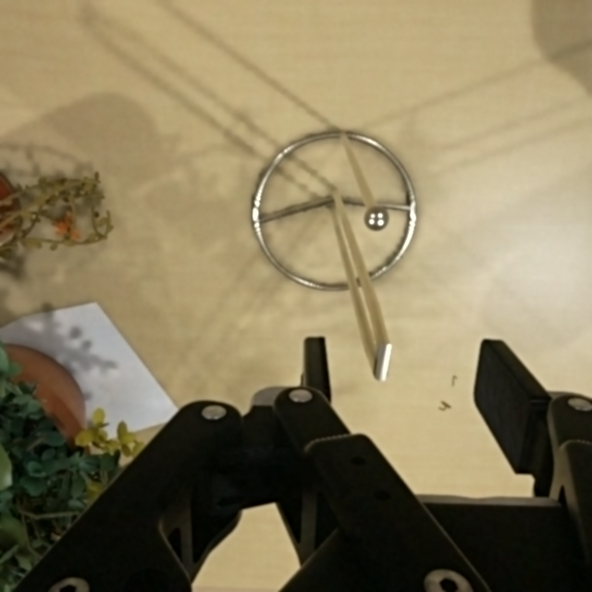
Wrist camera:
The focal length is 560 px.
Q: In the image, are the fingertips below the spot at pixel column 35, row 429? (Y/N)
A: N.
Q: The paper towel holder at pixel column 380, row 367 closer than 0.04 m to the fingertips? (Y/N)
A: Y
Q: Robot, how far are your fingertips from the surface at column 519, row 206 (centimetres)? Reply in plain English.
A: The distance from the fingertips to the surface at column 519, row 206 is 33.5 cm.
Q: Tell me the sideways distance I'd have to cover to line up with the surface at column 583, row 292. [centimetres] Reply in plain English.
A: Centering the tool tip on the surface at column 583, row 292 calls for a sideways translation of 21.6 cm to the right.
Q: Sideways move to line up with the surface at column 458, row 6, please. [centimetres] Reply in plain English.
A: The left-right offset of the surface at column 458, row 6 with respect to the end effector is 8.3 cm to the right.
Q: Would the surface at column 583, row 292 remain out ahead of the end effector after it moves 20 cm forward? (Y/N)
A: Y
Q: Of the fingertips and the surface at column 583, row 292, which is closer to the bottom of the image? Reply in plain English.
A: The fingertips are closer to the bottom edge than the surface at column 583, row 292.
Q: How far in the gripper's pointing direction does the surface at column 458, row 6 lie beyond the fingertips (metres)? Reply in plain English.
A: Counting only the direction the gripper points, the surface at column 458, row 6 is ahead of the jaw tips by 0.290 m.
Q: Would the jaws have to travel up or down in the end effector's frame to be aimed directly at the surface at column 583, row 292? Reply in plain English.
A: To aim directly at the surface at column 583, row 292, the end effector must shift, in its own frame, down.
